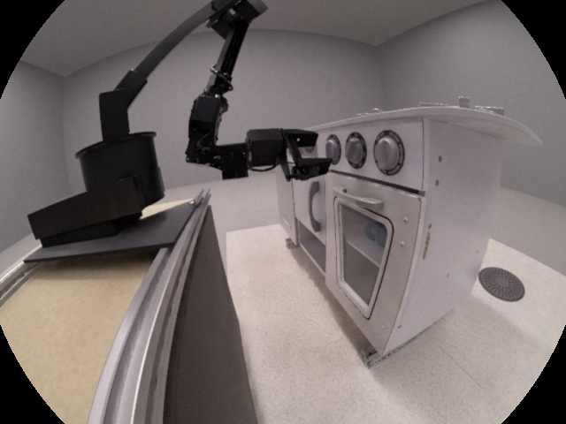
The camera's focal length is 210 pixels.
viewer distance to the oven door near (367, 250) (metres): 0.326
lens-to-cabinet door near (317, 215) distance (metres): 0.518
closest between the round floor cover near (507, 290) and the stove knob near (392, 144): stove knob
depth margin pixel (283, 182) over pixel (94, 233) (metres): 0.640
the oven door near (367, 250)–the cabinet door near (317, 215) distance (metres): 0.207
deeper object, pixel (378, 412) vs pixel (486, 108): pixel (378, 412)
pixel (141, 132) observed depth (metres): 0.163
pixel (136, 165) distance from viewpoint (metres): 0.165
